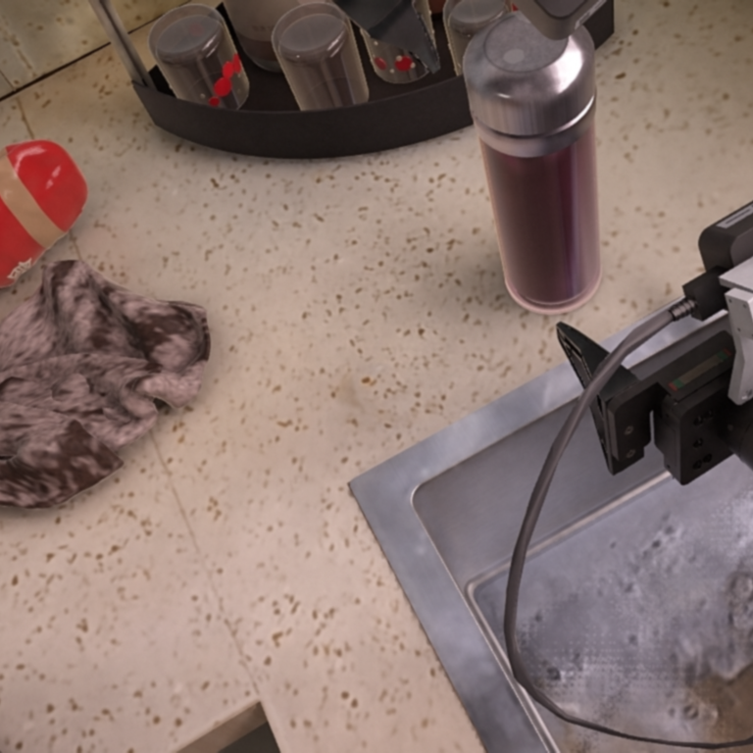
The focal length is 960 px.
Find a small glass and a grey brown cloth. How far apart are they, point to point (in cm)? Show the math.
Small glass: pixel (206, 58), depth ~ 67.1 cm
Grey brown cloth: pixel (1, 436), depth ~ 58.8 cm
Offset across the image ~ 28.1 cm
Depth offset = 67.1 - 58.8 = 8.3 cm
Straight-line distance = sqrt(offset across the image**2 + depth offset**2) = sqrt(28.1**2 + 8.3**2) = 29.3 cm
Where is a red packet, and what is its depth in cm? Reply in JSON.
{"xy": [4, 203], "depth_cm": 64.0}
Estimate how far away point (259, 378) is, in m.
0.61
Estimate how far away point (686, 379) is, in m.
0.44
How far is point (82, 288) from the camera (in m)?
0.64
